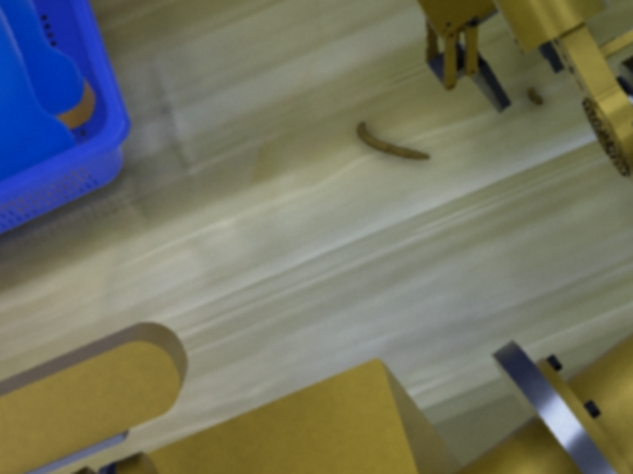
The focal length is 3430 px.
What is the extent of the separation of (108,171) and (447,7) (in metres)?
0.37

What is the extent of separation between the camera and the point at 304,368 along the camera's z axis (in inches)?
101.46

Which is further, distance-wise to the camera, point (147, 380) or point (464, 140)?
point (464, 140)

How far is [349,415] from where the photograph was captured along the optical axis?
1922 millimetres

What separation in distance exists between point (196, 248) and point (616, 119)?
0.51 metres

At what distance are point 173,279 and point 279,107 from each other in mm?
162

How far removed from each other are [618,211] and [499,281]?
10.2cm

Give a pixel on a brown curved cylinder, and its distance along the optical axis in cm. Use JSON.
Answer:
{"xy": [360, 129], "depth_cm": 264.3}

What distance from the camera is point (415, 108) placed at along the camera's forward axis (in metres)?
2.64

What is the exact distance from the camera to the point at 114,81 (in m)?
2.62

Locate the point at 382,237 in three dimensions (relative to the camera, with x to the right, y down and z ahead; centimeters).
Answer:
(5.0, 0.1, 260.4)

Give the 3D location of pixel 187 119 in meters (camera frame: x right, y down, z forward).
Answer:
(-0.102, -0.093, 2.709)

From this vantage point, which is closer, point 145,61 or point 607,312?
point 607,312

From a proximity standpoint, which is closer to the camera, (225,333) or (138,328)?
(138,328)

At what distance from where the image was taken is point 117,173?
2699 mm

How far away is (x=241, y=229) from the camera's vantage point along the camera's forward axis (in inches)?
104.27

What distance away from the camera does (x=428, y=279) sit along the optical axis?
2576mm

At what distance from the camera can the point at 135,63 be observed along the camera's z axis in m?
2.75
